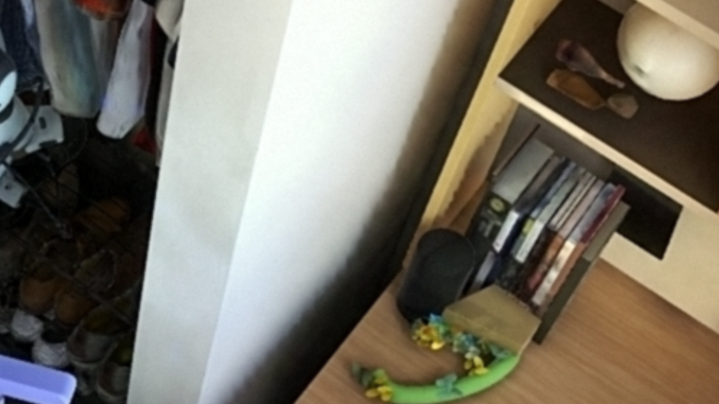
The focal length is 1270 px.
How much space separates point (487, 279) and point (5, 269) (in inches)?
38.33

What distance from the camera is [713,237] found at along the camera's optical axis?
2108mm

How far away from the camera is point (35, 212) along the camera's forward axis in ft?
8.055

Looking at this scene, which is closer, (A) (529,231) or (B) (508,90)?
(B) (508,90)

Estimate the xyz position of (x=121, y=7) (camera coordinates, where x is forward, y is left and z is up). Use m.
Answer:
(1.791, 0.336, 0.275)

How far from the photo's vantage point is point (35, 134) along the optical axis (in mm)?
2148

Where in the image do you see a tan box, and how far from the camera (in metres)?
[474, 318], 2.065 metres

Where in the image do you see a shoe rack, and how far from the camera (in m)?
[36, 254], 2.313 m

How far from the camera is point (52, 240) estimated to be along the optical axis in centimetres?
248.7

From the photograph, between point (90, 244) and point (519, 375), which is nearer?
point (519, 375)

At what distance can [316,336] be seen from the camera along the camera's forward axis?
2.430m

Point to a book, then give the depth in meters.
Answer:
[559,263], 1.986 meters

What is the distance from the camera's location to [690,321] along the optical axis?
88.23 inches

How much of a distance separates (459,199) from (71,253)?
2.744ft

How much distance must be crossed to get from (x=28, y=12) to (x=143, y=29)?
0.660 feet

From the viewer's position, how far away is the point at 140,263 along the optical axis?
2541 millimetres

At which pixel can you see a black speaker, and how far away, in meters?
(441, 276), 2.001 meters

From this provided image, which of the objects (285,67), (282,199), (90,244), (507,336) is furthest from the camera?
(90,244)

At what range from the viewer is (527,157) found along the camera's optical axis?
6.672 ft

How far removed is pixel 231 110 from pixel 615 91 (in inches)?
25.69

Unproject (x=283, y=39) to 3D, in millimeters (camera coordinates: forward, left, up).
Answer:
(1303, 78, 167)
